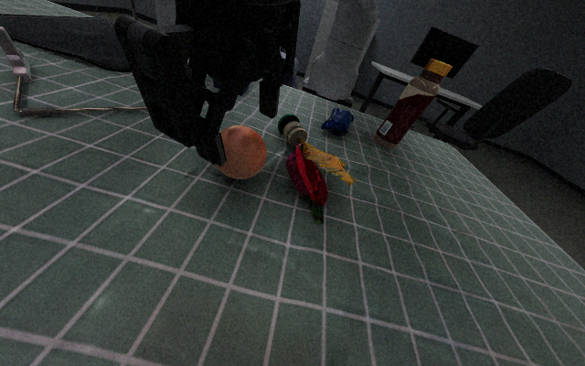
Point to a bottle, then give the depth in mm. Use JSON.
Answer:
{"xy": [424, 82], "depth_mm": 323}

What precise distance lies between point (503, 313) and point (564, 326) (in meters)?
0.086

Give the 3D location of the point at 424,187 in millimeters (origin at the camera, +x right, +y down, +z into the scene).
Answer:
(245, 8, 328)

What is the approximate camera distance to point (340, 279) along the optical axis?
0.164 m

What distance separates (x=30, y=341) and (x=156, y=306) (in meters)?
0.054

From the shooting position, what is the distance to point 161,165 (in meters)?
0.200

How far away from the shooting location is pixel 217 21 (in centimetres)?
9.2

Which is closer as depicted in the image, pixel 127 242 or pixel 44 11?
pixel 127 242

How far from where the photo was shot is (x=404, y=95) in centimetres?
35.2

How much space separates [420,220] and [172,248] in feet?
0.998

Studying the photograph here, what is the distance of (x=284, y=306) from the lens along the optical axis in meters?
0.137

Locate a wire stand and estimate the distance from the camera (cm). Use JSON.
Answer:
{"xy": [21, 73], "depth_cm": 22.8}

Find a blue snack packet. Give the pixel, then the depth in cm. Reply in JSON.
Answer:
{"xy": [339, 123], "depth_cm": 36.4}

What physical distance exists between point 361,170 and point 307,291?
0.722 feet

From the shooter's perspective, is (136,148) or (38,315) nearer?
(38,315)

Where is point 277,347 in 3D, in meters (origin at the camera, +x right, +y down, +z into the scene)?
(-0.010, 0.111, 0.119)

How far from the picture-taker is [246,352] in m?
0.113

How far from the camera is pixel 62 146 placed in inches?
7.10

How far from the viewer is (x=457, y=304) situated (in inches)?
7.05

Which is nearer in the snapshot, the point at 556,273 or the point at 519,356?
the point at 519,356
